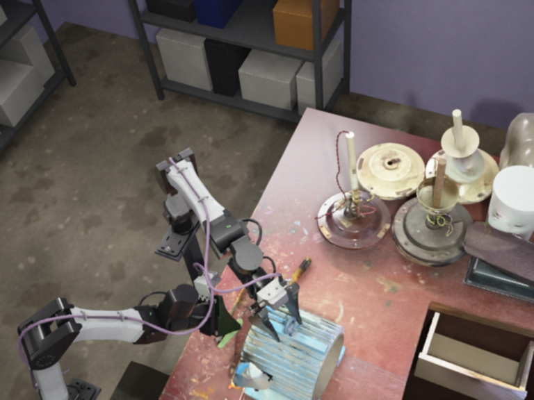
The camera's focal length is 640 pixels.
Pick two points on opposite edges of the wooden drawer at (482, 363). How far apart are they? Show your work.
Physical size ~ 26.9 cm
Opposite edges: (424, 346), (527, 377)
Apparent size = sqrt((527 - 424)**2 + (377 - 346)**2) = 108 px
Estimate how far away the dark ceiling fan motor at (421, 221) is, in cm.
178.5
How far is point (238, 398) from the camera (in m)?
1.603
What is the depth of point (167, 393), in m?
1.628
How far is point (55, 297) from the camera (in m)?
3.040
